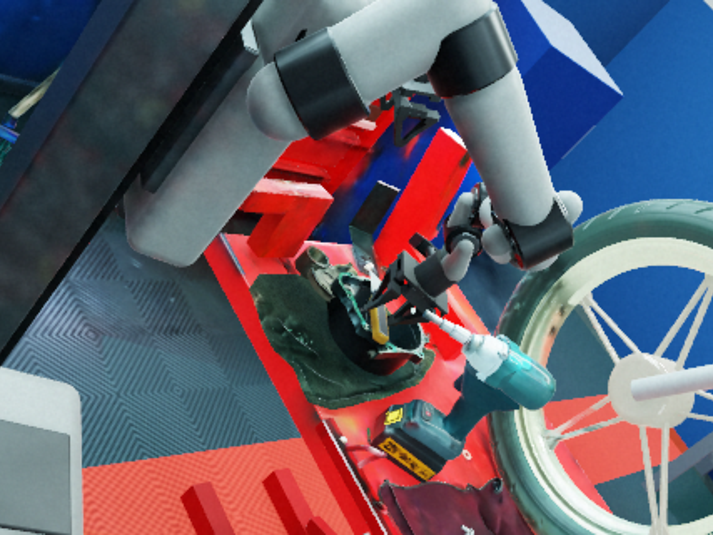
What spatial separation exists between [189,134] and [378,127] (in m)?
1.671

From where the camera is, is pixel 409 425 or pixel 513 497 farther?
pixel 513 497

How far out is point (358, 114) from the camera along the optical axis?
2.912ft

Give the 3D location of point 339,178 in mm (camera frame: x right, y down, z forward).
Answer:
(-50, -268, 2753)

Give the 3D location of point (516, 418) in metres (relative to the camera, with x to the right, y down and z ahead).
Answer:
(0.261, 0.246, 1.493)

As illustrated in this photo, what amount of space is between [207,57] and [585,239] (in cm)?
73.7

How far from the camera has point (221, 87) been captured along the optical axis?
0.990 m

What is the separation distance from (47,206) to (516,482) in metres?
0.834

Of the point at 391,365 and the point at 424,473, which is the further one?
the point at 391,365

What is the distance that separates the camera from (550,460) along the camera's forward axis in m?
1.463

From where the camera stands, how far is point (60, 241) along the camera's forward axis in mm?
1102

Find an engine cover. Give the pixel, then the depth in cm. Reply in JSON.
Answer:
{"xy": [404, 346], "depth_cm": 151.2}

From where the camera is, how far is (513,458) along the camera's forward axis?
1470 millimetres

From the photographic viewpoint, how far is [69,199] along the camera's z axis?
106.1 centimetres

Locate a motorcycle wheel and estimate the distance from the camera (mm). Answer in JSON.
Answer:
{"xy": [528, 440], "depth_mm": 1475}

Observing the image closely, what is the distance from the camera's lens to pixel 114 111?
99.1 cm

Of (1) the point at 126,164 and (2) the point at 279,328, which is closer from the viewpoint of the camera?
(1) the point at 126,164

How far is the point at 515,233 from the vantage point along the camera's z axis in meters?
0.978

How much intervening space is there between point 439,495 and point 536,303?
0.362 metres

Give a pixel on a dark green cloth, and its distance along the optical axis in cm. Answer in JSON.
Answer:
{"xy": [306, 320], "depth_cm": 144.8}
